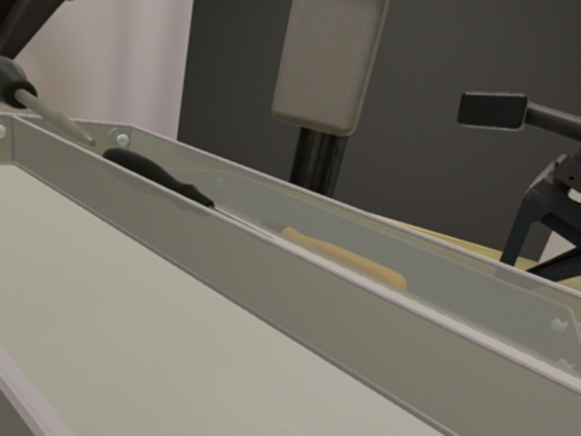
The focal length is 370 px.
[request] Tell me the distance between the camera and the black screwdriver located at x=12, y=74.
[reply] 8.8 centimetres
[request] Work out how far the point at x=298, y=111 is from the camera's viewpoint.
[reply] 72.4 centimetres
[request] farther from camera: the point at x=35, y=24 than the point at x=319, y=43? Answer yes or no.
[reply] No
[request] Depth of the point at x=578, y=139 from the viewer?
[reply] 24.5 centimetres
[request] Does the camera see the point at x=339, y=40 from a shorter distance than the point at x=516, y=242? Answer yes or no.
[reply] No
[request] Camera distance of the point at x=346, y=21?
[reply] 66.1 centimetres
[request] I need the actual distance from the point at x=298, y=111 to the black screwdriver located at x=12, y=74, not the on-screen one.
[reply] 66.4 centimetres
